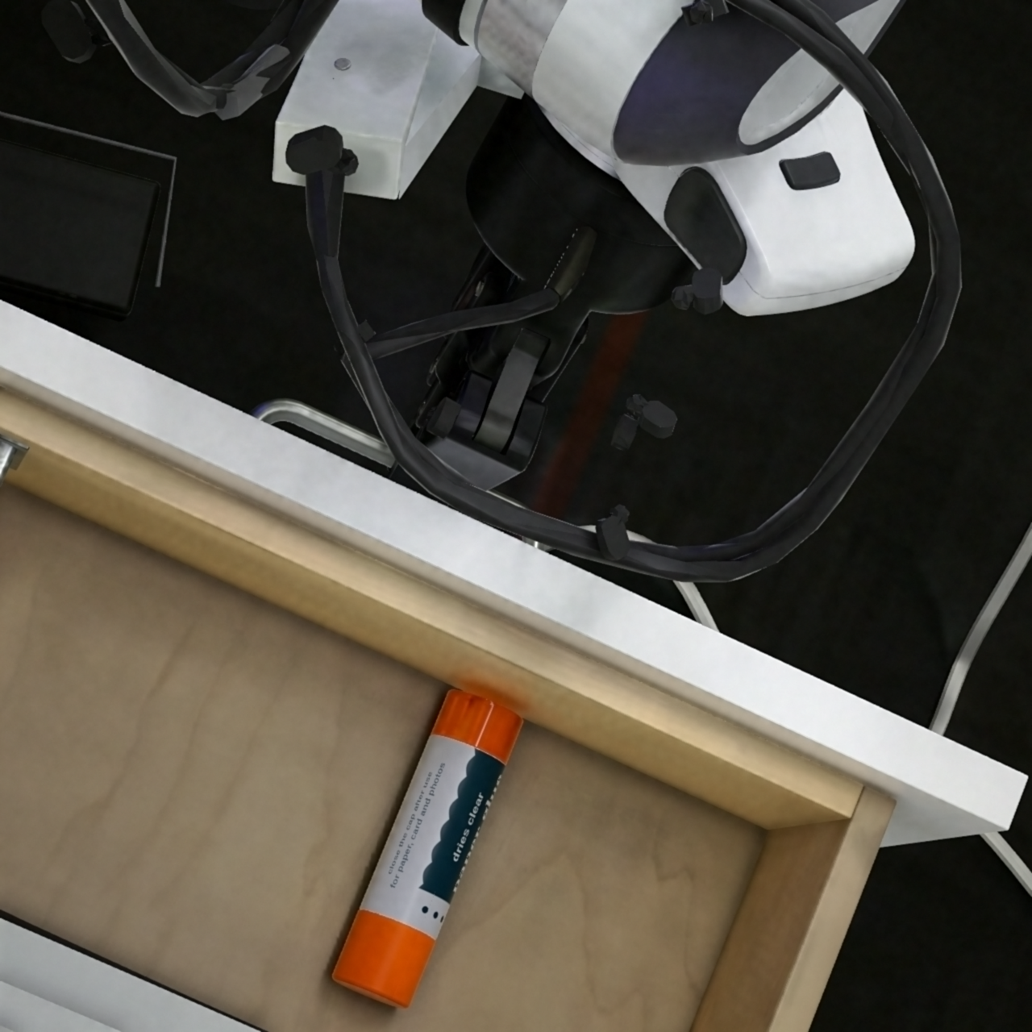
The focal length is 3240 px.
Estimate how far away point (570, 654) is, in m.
1.013
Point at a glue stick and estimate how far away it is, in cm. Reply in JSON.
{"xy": [464, 784], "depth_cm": 105.6}
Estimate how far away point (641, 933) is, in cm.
109.1
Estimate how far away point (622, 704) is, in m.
1.015
